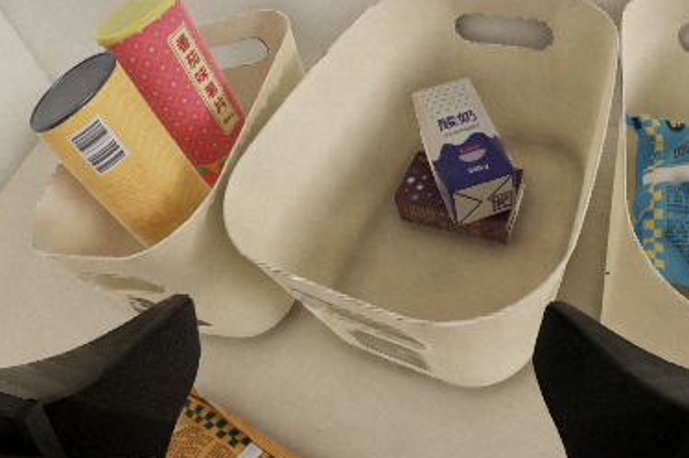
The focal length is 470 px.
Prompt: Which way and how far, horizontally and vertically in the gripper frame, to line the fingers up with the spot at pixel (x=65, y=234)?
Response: Left 23.7 centimeters, then down 4.7 centimeters.

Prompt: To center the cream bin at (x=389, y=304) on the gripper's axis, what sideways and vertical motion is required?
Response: Right 1.1 centimeters, then down 10.0 centimeters.

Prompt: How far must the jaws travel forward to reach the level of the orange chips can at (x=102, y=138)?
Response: 12.2 centimeters.

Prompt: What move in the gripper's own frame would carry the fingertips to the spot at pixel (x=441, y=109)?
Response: Right 4.9 centimeters, then up 3.2 centimeters, then forward 21.9 centimeters.

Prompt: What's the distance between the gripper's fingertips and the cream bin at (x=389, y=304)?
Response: 20.7 centimeters.

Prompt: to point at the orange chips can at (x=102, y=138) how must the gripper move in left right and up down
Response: Left 15.1 centimeters, then up 3.4 centimeters.

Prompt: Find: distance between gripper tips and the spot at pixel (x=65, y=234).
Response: 29.9 centimeters.

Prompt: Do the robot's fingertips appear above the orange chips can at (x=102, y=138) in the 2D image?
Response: No.

